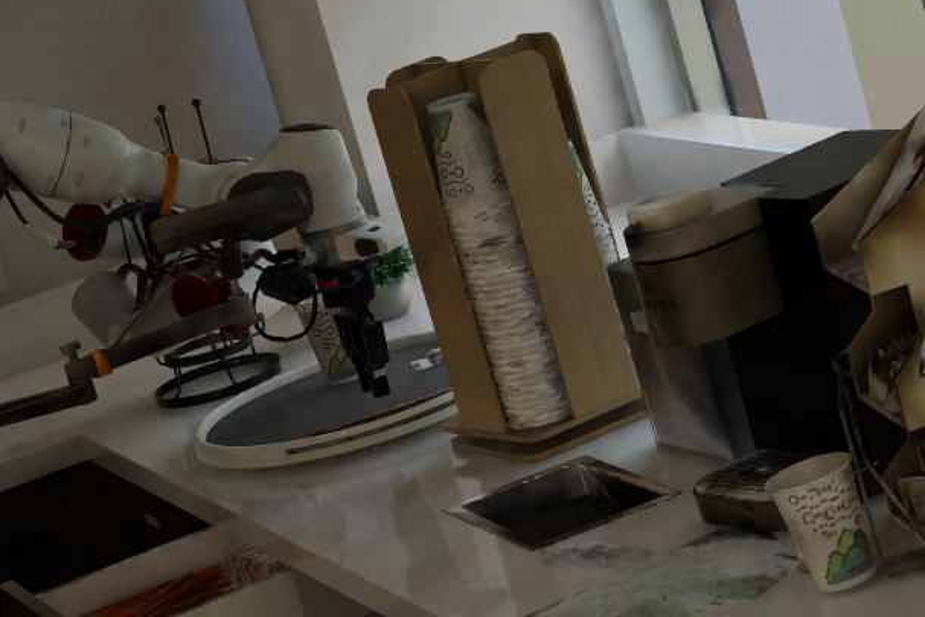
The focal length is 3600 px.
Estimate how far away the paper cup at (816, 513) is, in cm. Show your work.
Real span ≈ 13.3 cm
Opposite edges: (805, 460), (834, 590)
Span in the image = √((834 − 805)² + (590 − 460)²) = 133 px
Distance = focal length × real span / span in the image = 3600 × 13.3 / 133 = 360.0 cm
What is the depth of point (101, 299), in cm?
510.5
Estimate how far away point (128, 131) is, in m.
5.71
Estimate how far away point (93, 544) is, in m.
5.12
